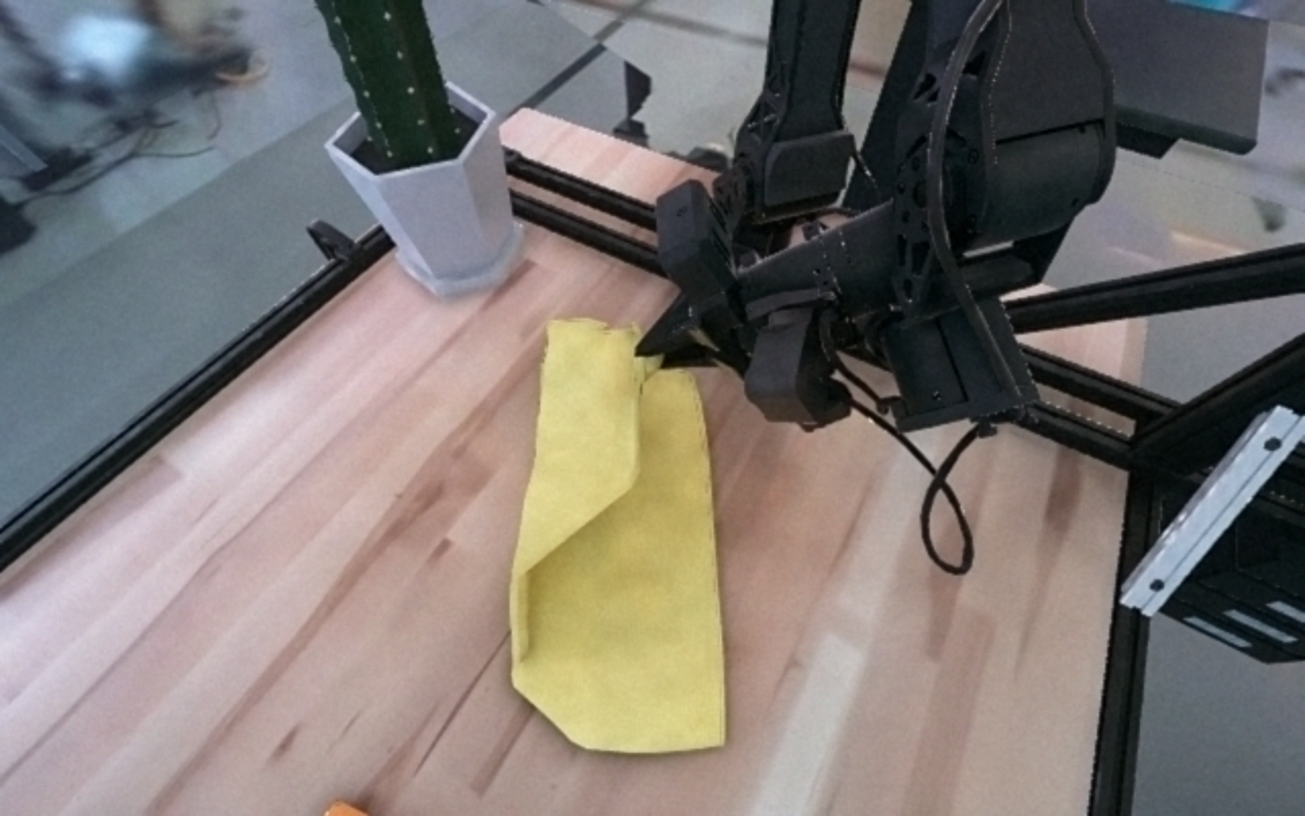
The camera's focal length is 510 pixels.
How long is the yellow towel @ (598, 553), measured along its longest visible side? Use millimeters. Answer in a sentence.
A ruler laid along the yellow towel @ (598, 553) would read about 278mm.
